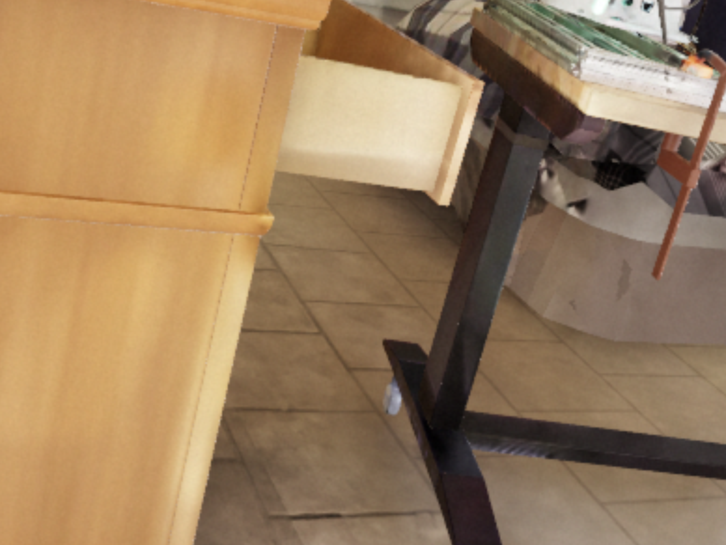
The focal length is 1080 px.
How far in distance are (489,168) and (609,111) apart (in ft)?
1.208

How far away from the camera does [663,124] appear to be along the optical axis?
1.293 m

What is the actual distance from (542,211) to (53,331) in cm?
185.5

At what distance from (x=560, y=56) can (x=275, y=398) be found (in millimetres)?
904

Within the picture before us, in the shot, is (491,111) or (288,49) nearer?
(288,49)

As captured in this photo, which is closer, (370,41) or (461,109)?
(461,109)

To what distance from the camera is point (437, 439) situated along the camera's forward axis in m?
1.687

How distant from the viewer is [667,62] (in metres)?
1.507

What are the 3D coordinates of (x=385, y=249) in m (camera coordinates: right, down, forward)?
(0.060, -0.062, 2.865)

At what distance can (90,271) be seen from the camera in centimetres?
107.4

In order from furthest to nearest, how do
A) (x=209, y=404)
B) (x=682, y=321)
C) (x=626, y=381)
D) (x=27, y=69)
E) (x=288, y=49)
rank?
(x=682, y=321) → (x=626, y=381) → (x=209, y=404) → (x=288, y=49) → (x=27, y=69)

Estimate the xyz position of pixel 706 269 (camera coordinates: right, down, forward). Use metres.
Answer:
(0.852, -0.006, 2.636)

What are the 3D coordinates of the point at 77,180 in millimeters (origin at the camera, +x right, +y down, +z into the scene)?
(-268, -87, 1029)

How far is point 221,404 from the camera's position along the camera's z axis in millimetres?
1194

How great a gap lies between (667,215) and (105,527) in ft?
5.469

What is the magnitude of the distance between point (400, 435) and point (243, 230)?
950mm

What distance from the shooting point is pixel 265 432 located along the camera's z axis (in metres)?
1.883

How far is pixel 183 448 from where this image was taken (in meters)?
1.202

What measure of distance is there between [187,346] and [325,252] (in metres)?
1.597

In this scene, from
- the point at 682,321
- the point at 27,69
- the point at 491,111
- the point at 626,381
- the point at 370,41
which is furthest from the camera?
the point at 491,111

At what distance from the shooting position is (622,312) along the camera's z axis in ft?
8.545

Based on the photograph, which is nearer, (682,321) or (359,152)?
(359,152)

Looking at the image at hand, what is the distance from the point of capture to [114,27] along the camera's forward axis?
979 millimetres
